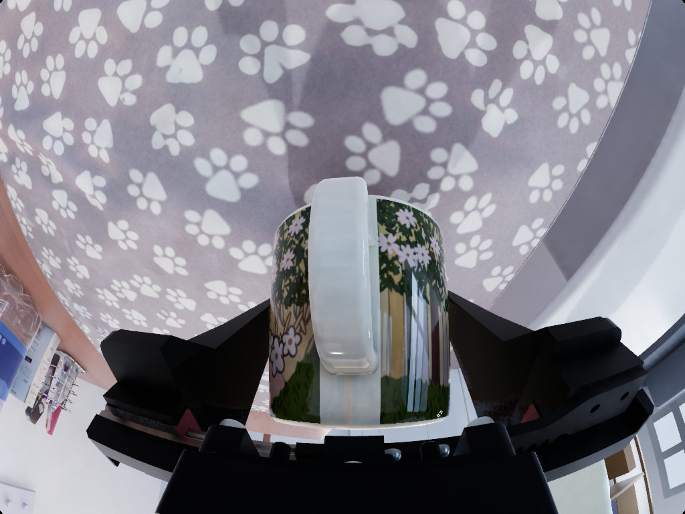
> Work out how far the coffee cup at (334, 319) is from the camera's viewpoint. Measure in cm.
6.2 cm
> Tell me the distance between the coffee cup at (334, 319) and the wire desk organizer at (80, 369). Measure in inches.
28.2 in
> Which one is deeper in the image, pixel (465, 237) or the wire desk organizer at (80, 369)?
The wire desk organizer at (80, 369)
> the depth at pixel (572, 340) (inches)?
2.1 in
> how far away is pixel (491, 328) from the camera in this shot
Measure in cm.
8.8 cm
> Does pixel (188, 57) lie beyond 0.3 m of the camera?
No
